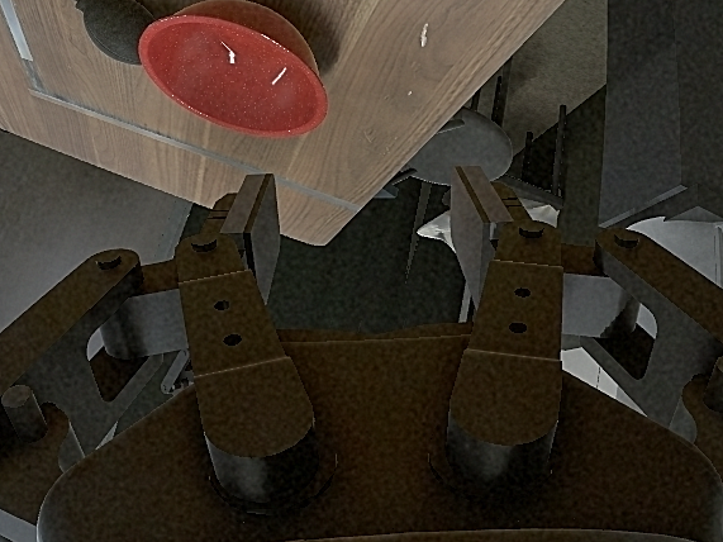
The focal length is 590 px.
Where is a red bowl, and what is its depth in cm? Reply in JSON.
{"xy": [231, 41], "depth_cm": 50.1}
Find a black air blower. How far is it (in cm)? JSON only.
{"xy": [109, 13], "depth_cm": 44.8}
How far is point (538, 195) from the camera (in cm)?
169.2
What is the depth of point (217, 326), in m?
0.079
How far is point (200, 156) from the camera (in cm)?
76.0
